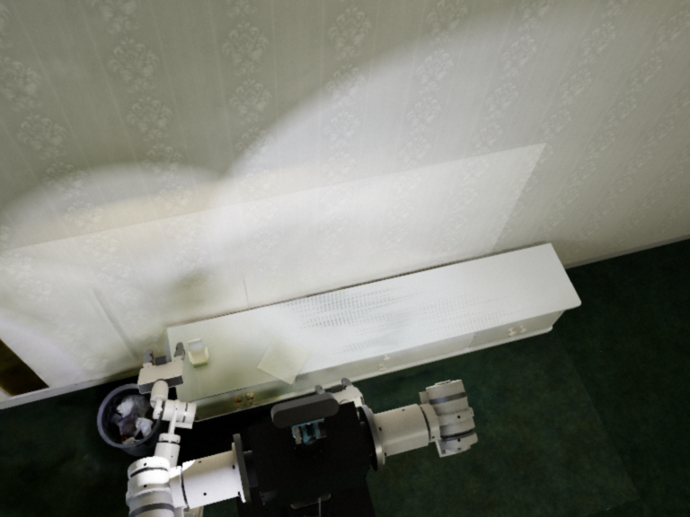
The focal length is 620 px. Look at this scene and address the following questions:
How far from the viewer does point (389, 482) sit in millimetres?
2750

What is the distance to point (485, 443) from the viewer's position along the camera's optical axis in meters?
2.864

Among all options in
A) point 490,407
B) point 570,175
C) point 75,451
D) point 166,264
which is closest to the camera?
point 166,264

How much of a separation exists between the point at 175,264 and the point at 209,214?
0.306m

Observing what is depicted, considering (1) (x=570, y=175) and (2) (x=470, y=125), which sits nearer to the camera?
(2) (x=470, y=125)

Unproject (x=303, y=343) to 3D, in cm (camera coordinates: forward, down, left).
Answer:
(259.5, 35.8, 17.6)

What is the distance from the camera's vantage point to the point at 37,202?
1.750 metres

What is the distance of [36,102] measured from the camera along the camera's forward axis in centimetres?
146.4

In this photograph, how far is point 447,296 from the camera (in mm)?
2751

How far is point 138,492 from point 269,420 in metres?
1.371

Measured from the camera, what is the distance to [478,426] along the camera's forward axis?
2903mm

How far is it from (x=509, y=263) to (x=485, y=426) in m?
0.780

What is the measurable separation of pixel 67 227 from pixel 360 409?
1.043 meters

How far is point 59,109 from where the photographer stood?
150.1 centimetres

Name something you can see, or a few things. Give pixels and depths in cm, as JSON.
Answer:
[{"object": "small green cardboard box", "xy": [196, 348], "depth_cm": 250.2}, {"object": "thin square sheet", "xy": [290, 359], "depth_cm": 255.4}]

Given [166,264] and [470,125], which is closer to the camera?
[470,125]

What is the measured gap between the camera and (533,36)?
1.761 meters

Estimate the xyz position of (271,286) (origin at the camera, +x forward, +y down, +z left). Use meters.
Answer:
(2.576, 0.118, 0.306)
